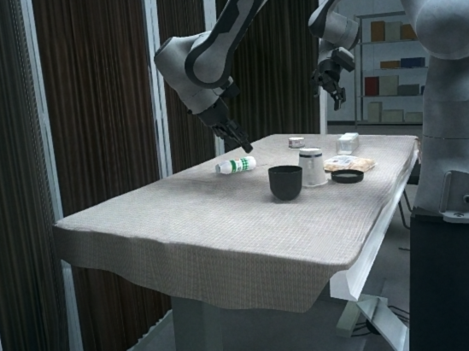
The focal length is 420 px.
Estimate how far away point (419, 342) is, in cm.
80.8
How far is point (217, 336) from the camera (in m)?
0.877
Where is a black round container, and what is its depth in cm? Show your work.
Position in the image: (290, 190)
Edge pixels: (269, 183), (302, 183)
Apparent span = 302 − 269 = 33 px
Actual span ≈ 7.2 cm
Depth = focal length × actual span ÷ apparent span = 420 × 7.2 ÷ 33 = 91.6 cm
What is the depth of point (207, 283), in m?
0.697
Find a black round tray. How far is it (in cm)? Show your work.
Position in the image: (359, 174)
Edge pixels: (330, 176), (363, 176)
Apparent span = 363 − 330 = 33 px
Actual span ≈ 8.0 cm
Depth = focal length × actual span ÷ apparent span = 420 × 8.0 ÷ 33 = 101.8 cm
